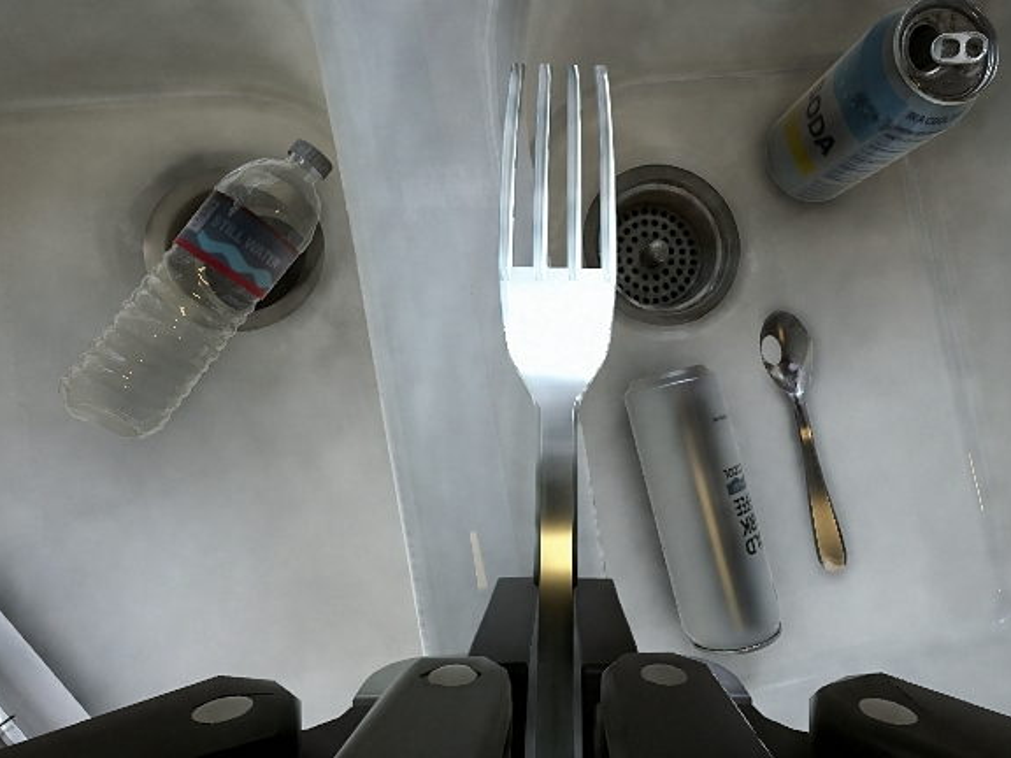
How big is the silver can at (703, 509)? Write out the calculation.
Actual size ≈ 15.7 cm
Edges: (668, 372), (740, 654)
Size in pixels = √((740 − 668)² + (654 − 372)²) = 291 px
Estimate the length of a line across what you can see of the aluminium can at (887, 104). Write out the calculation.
Actual size ≈ 6.4 cm
Edges: (841, 56), (923, 143)
Size in pixels = √((923 − 841)² + (143 − 56)²) = 120 px
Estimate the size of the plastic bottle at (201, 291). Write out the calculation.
Actual size ≈ 19.4 cm
Edges: (95, 424), (306, 161)
Size in pixels = √((306 − 95)² + (424 − 161)²) = 337 px
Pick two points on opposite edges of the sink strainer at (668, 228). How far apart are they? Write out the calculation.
Actual size ≈ 8.7 cm
Edges: (668, 184), (668, 311)
Size in pixels = 311 − 184 = 127 px
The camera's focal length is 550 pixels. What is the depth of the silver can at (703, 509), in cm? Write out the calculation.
Distance = focal length × actual size ÷ size in pixels = 550 × 15.7 ÷ 291 = 29.7 cm
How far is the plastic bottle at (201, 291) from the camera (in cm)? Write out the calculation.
Distance = focal length × actual size ÷ size in pixels = 550 × 19.4 ÷ 337 = 31.7 cm
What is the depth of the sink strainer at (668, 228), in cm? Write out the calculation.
Distance = focal length × actual size ÷ size in pixels = 550 × 8.7 ÷ 127 = 37.7 cm
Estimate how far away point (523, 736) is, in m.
0.060
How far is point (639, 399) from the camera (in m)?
0.314
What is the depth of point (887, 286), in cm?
38.7
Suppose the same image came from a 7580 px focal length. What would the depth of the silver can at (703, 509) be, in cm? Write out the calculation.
Distance = focal length × actual size ÷ size in pixels = 7580 × 15.7 ÷ 291 = 409.0 cm
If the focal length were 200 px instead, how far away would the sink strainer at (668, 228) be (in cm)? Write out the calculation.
Distance = focal length × actual size ÷ size in pixels = 200 × 8.7 ÷ 127 = 13.7 cm
